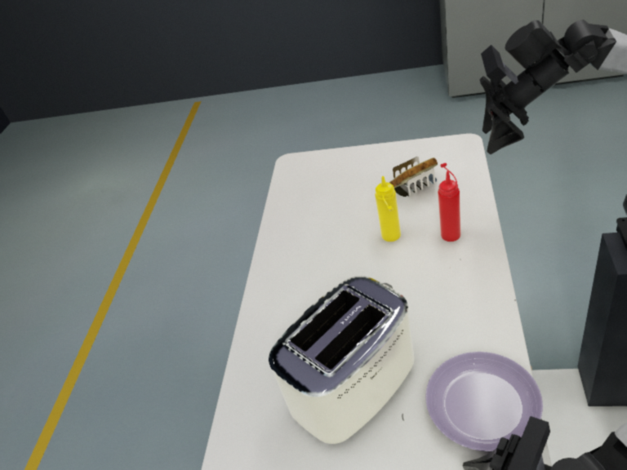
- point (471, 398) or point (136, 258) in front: point (471, 398)
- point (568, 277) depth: 6.8 ft
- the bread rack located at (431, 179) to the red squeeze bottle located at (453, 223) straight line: 0.8 ft
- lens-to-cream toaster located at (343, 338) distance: 3.3 ft
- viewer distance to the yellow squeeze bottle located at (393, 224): 4.4 ft
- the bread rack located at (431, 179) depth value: 5.0 ft
